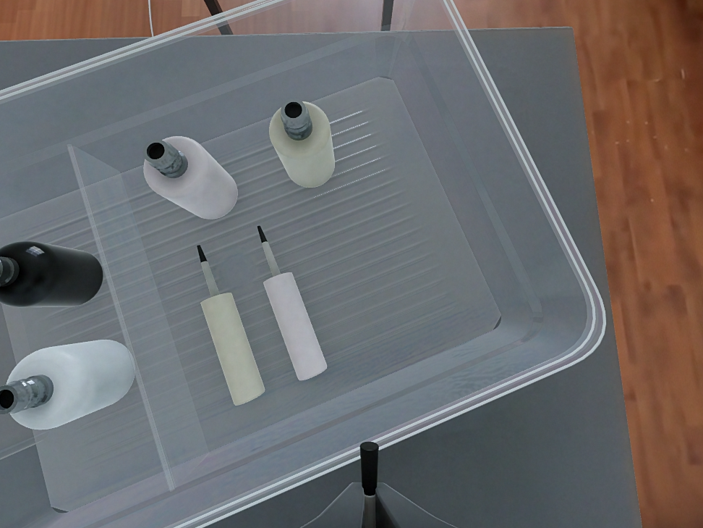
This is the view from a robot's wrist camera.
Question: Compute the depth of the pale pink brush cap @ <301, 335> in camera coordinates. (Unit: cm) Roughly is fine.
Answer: 15

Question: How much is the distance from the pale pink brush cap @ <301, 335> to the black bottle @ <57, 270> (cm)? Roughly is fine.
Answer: 12

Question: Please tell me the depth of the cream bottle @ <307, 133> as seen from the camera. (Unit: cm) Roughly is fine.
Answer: 14

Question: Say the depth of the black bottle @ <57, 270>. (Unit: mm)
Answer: 141

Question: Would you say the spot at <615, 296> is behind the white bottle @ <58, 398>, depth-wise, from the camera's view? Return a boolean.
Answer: true

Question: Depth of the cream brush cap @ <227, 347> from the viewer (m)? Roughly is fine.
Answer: 0.15

